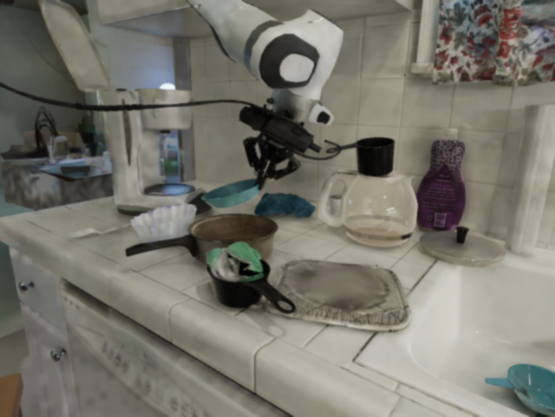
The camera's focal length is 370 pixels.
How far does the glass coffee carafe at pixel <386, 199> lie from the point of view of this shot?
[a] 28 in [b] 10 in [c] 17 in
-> [a]
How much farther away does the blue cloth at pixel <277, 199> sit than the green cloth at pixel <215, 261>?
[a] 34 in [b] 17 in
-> [b]
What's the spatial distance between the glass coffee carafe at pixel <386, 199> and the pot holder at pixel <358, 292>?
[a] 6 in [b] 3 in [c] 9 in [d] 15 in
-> [c]
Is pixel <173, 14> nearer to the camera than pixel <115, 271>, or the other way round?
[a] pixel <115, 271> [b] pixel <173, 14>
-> [a]
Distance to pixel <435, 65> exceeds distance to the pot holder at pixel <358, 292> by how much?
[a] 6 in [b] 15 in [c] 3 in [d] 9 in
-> [d]
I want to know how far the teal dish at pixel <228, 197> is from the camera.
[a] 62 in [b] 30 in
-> [b]
